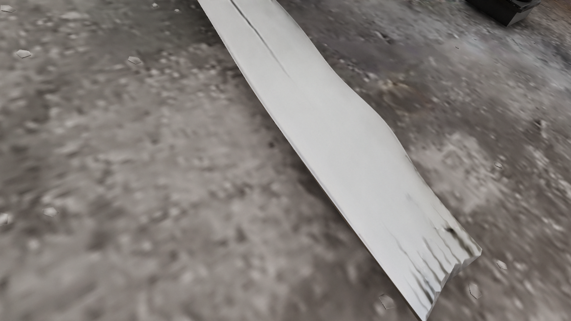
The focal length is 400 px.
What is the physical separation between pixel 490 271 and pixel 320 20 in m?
0.235

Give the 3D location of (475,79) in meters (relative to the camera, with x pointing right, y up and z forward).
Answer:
(0.165, 0.070, 0.349)

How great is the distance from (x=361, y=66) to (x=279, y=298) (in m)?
0.202

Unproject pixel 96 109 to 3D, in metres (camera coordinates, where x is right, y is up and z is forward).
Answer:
(-0.102, 0.027, 0.217)

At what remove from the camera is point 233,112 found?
24.3 centimetres

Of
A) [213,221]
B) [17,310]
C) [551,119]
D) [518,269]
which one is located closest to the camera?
[17,310]

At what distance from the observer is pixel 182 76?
253mm

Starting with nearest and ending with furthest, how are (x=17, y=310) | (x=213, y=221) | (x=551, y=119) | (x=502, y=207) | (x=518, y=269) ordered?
1. (x=17, y=310)
2. (x=213, y=221)
3. (x=518, y=269)
4. (x=502, y=207)
5. (x=551, y=119)

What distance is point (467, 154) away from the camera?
27.6 cm

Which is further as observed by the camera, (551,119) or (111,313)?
(551,119)

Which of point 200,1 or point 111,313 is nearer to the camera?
point 111,313

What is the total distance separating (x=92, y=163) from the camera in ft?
0.638

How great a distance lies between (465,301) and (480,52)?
10.73 inches

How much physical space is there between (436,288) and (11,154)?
0.642 ft

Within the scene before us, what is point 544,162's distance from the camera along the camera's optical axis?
11.59 inches

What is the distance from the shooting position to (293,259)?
0.620 ft

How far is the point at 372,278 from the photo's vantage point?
193mm

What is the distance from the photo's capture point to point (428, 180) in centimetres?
24.9

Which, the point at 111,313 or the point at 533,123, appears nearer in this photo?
the point at 111,313

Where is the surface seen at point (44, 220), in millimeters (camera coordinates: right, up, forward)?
(-102, -25, 170)

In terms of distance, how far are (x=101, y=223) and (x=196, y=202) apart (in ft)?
0.138

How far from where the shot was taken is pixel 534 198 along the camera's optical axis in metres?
0.264

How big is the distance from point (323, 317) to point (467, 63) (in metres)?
0.285
